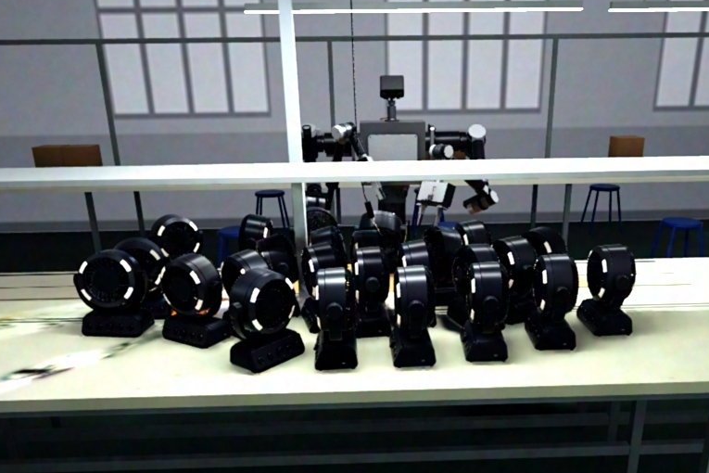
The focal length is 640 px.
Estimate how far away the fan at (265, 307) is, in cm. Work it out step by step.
True span: about 28.2 cm
Opposite edges: (264, 268), (267, 369)
Apparent span = sqrt((267 - 264)^2 + (369 - 268)^2) = 101 px
Depth = focal length * true span / apparent span = 640 * 28.2 / 101 = 178.7 cm
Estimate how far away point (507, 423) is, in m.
2.590
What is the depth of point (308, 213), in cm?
257.0
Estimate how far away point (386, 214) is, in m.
2.555
